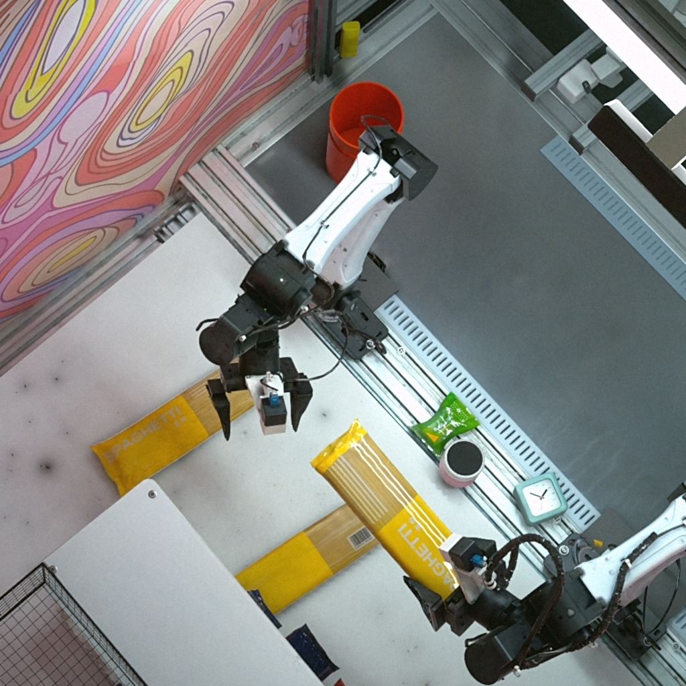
Is the yellow block at (346, 35) set back farther from the camera than the point at (149, 662)?
A: No B: Yes
B
Which is closer: the black wire basket at (27, 575), the green snack bag at (443, 420)?
A: the green snack bag B: the black wire basket
B
What depth does the camera see the point at (362, 17) at?
A: 6.67 metres B: 3.94 metres
B
What's the camera's distance to the light teal alarm clock at (538, 490)?
A: 0.82 metres B: 2.86 metres C: 5.37 metres D: 1.53 metres
B
